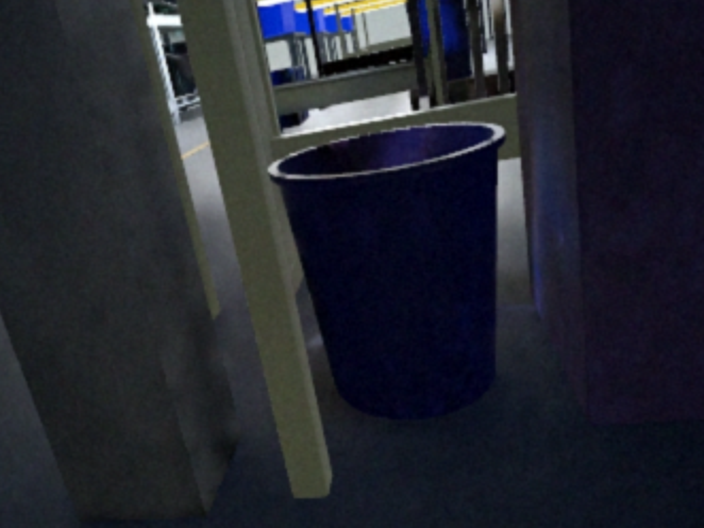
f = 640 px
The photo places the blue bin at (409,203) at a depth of 24 inches.
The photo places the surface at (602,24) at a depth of 21 inches.
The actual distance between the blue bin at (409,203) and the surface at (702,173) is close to 9 inches.
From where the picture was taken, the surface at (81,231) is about 20 inches away.
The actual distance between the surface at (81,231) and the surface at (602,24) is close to 18 inches.
